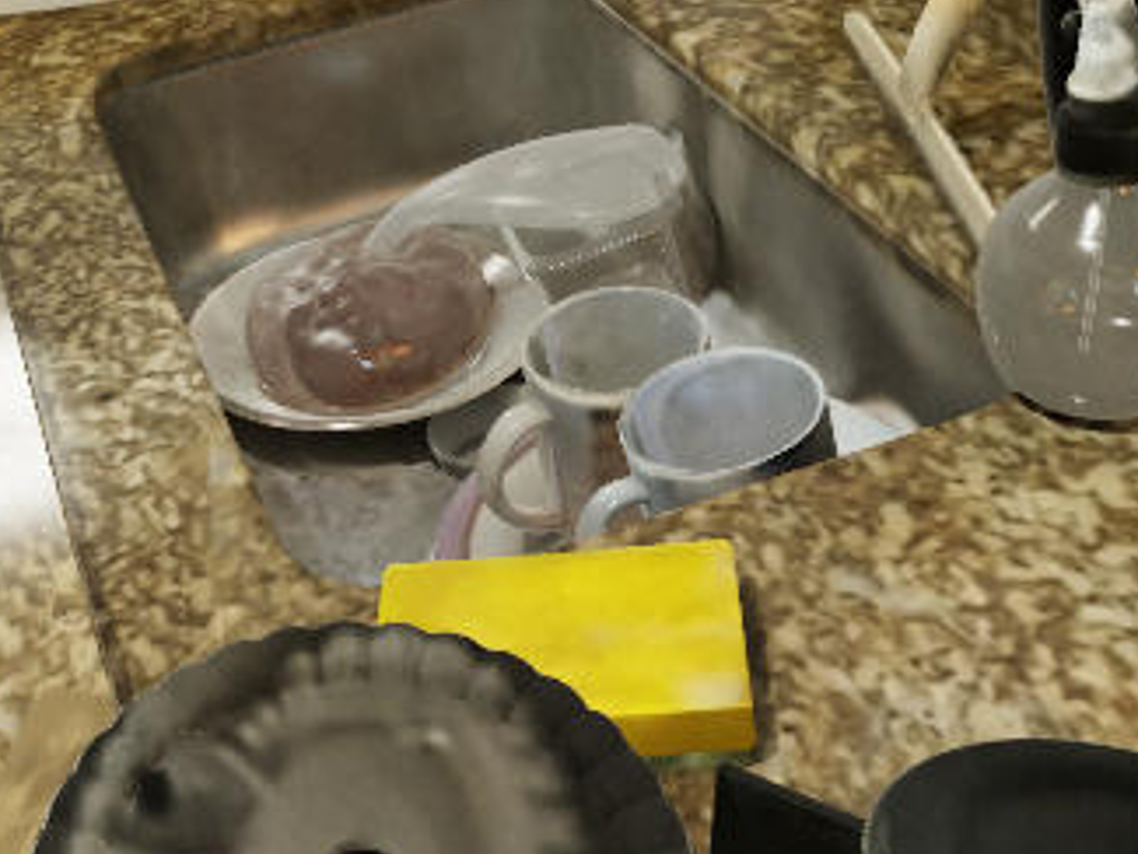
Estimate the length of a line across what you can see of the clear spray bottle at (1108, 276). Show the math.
Physical size ≈ 8.1 cm
Endpoints: (1108, 189), (1108, 419)
Apparent size = 419 - 189 = 230 px
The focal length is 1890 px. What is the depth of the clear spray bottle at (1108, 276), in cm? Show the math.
Distance from the camera = focal length × physical size / apparent size = 1890 × 8.1 / 230 = 66.6 cm
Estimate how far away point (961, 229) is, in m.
0.793
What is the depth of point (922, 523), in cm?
63.7
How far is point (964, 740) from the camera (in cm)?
55.1
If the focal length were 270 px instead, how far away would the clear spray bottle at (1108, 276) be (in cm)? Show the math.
Distance from the camera = focal length × physical size / apparent size = 270 × 8.1 / 230 = 9.5 cm
